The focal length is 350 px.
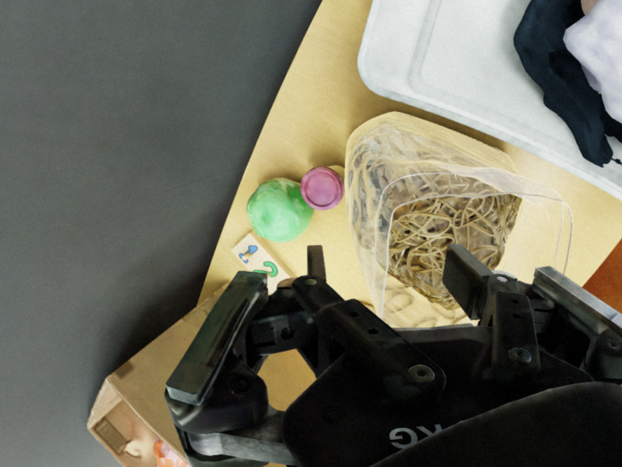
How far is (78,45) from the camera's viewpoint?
181mm

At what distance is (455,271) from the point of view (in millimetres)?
151

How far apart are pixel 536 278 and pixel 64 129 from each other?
0.314 m

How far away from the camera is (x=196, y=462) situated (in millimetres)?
70

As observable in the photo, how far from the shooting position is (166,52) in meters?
0.261

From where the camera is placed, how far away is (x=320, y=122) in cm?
40.4

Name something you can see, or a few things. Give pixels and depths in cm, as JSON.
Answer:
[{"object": "green ball", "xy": [274, 218], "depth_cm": 38.9}]

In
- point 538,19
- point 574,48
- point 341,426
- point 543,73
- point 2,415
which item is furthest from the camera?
point 2,415

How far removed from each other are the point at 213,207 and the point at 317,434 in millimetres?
503

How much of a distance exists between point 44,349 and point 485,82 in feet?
1.926

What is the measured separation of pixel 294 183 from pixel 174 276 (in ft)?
0.930

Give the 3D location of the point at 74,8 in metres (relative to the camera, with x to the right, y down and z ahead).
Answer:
(-0.157, -0.151, 0.157)

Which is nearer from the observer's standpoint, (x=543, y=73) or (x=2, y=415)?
(x=543, y=73)

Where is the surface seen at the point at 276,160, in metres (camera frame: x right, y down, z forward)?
(-0.045, -0.096, 0.445)

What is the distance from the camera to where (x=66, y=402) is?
407 millimetres

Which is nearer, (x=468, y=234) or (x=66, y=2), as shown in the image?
(x=66, y=2)

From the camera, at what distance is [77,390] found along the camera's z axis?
1.395 feet

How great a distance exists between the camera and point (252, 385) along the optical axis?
0.071 meters
